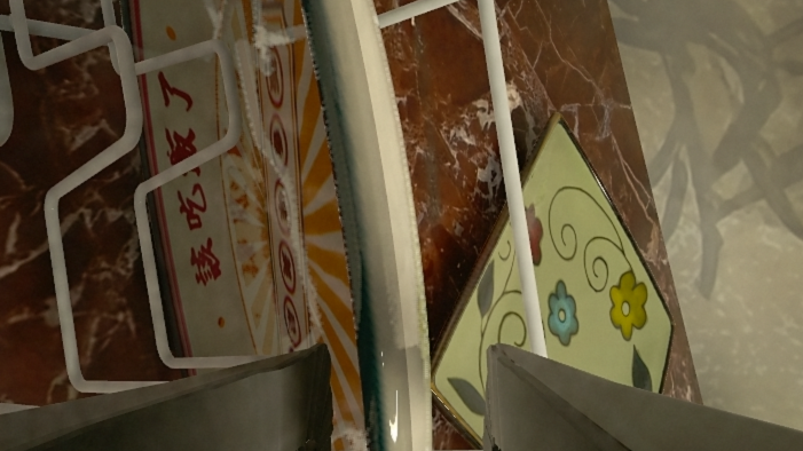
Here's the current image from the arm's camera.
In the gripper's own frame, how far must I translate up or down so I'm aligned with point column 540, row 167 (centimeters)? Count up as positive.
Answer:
-3.1
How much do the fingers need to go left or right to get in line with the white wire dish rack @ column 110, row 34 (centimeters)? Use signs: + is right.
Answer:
-6.8
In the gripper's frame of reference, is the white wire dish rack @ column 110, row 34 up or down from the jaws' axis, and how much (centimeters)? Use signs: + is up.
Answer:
4.5
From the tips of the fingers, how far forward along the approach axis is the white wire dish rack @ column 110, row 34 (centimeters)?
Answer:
7.9
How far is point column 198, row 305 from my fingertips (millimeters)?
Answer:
158
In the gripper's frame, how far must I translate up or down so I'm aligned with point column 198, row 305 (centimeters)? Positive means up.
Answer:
-4.1
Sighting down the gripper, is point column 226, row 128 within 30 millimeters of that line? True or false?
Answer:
false
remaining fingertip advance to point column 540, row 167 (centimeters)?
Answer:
31.7
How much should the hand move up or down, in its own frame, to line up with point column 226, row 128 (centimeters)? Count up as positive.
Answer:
2.0
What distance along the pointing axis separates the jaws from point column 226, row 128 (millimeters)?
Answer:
115
